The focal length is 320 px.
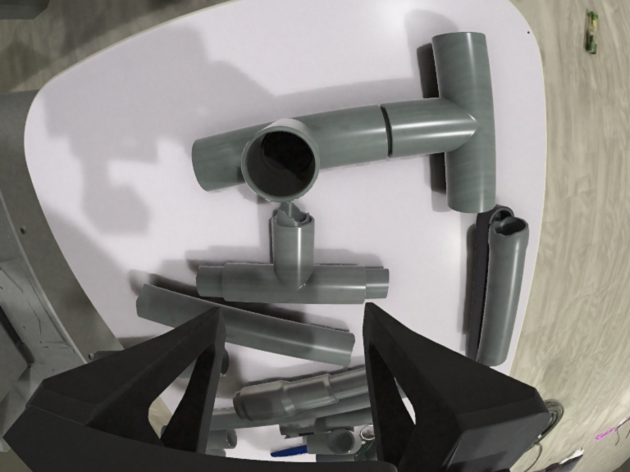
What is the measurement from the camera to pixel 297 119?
15.9 cm

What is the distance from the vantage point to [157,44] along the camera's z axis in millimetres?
159

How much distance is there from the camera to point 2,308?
27.5 cm

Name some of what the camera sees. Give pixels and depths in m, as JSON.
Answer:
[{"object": "grey pipe fitting", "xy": [294, 155], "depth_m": 0.183}, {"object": "small grey tee", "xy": [253, 282], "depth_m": 0.199}, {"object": "long grey pipe", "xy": [340, 343], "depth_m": 0.225}, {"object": "grey stepped pipe", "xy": [267, 401], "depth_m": 0.245}]

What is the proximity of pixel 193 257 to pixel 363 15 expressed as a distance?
0.194 meters

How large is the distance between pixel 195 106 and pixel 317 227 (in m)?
0.109

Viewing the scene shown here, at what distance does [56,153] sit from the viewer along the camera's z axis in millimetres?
184

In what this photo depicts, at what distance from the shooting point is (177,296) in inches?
8.61

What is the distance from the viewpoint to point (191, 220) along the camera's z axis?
20.8 cm

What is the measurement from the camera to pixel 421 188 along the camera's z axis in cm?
19.9

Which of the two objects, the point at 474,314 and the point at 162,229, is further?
the point at 474,314

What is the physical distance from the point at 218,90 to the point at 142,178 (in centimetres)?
7.9

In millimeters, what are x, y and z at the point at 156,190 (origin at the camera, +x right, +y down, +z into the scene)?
(-107, -31, 199)

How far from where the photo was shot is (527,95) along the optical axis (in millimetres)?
170

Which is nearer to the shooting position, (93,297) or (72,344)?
(93,297)

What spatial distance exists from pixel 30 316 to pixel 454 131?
456 millimetres

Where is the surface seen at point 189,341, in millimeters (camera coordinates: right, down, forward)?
(-36, 30, 85)

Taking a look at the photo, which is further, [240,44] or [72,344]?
[72,344]
